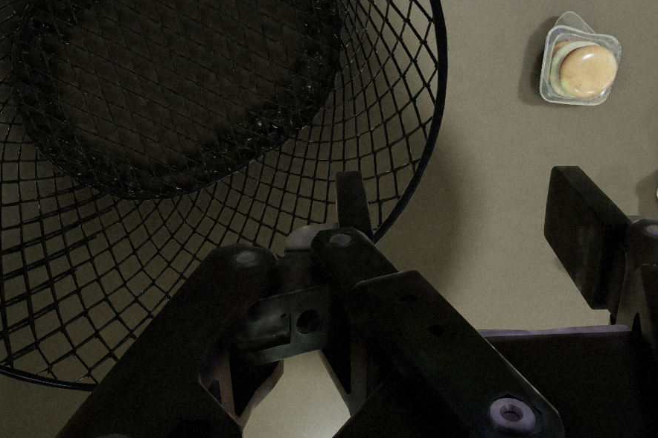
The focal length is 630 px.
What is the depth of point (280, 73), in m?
0.292
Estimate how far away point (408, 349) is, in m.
0.089
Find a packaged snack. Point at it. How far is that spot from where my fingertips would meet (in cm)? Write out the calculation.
Where the fingertips would meet: pixel (452, 199), depth: about 17.6 cm
Packaged snack: pixel (588, 77), depth: about 27.7 cm
Ahead = object depth - fingertip depth = 27.7 - 17.6 = 10.1 cm
Right of the fingertips: about 7.5 cm
Down from the fingertips: about -5.3 cm
Distance = sqrt(ahead^2 + right^2 + down^2) = sqrt(10.1^2 + 7.5^2 + (-5.3)^2) = 13.7 cm
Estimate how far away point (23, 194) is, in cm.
30.4
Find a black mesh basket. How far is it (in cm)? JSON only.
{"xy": [439, 27], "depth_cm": 18.2}
